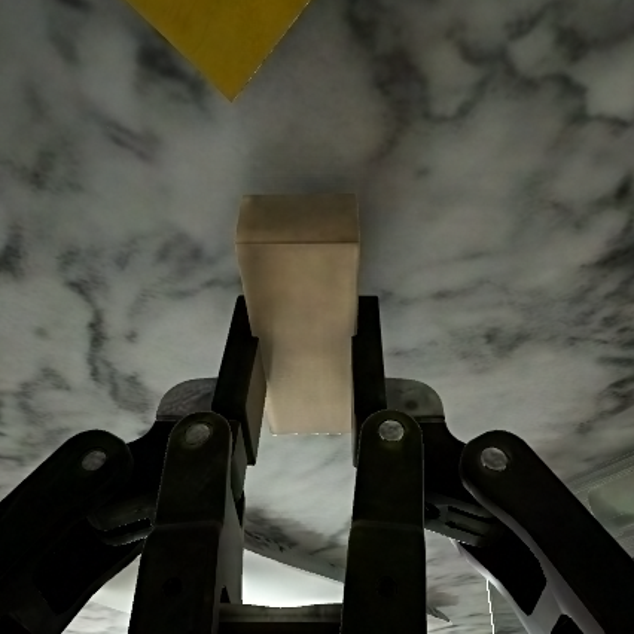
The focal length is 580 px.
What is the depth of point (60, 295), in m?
0.167
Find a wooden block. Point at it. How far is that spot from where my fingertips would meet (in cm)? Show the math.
Where the fingertips would meet: at (309, 323), depth ≈ 15.2 cm
Wooden block: at (302, 253), depth ≈ 11.3 cm
Forward = object depth - fingertip depth = 11.3 - 15.2 = -3.9 cm
Right of the fingertips ≈ 0.1 cm
Down from the fingertips ≈ -1.7 cm
Straight-line distance = sqrt(forward^2 + right^2 + down^2) = sqrt((-3.9)^2 + 0.1^2 + (-1.7)^2) = 4.3 cm
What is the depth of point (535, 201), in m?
0.140
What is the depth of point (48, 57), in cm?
11.5
